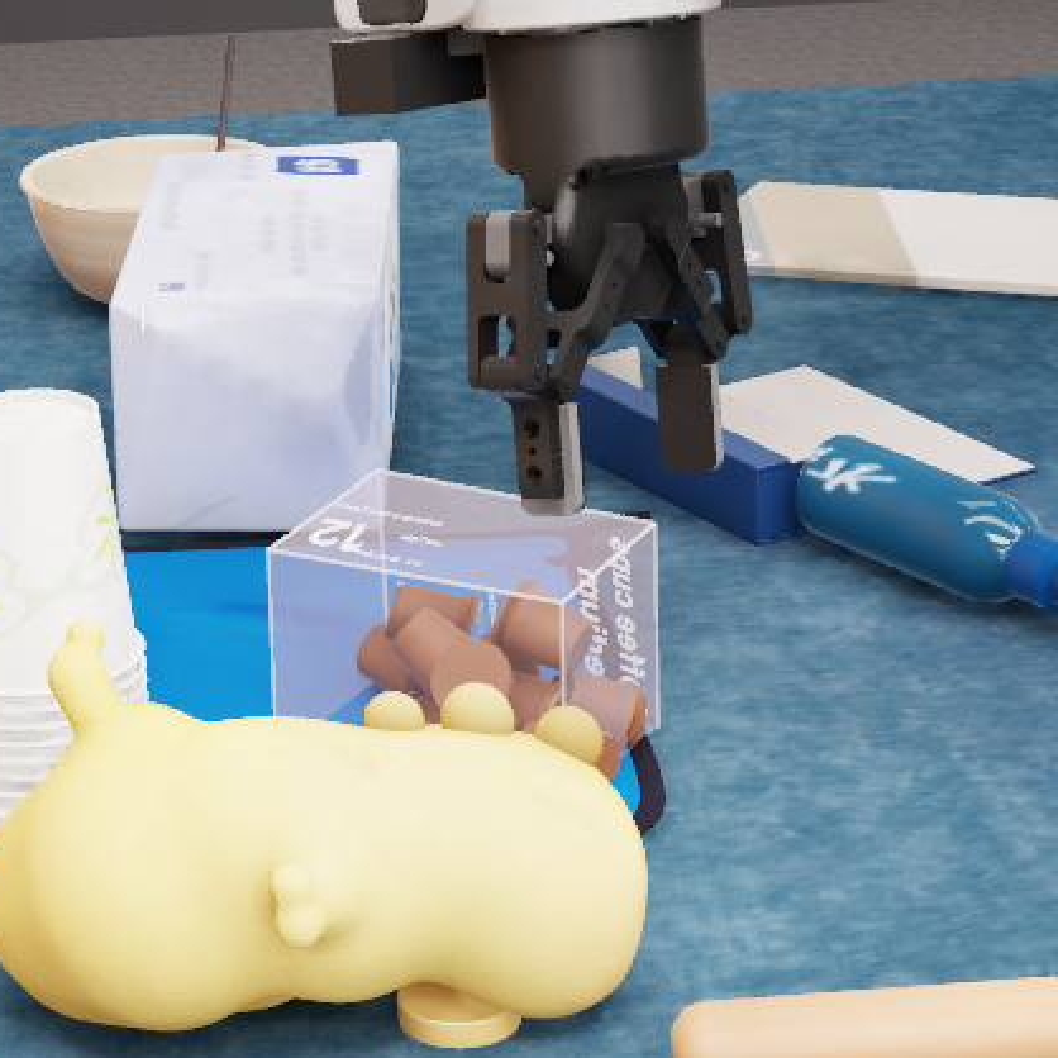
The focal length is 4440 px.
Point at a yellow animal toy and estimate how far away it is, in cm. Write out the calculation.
Location: (340, 856)
Edges: (12, 809), (645, 910)
Size in the image = sqrt((645 - 12)**2 + (910 - 809)**2) = 641 px
Physical size ~ 19.7 cm
Depth = focal length * physical size / size in the image = 4440 * 19.7 / 641 = 136.5 cm
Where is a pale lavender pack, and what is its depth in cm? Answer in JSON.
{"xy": [208, 287], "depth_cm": 175.6}
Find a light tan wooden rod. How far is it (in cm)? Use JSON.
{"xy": [854, 1023], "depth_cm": 133.0}
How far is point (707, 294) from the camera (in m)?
1.547
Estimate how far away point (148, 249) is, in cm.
180.3
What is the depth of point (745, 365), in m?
1.951
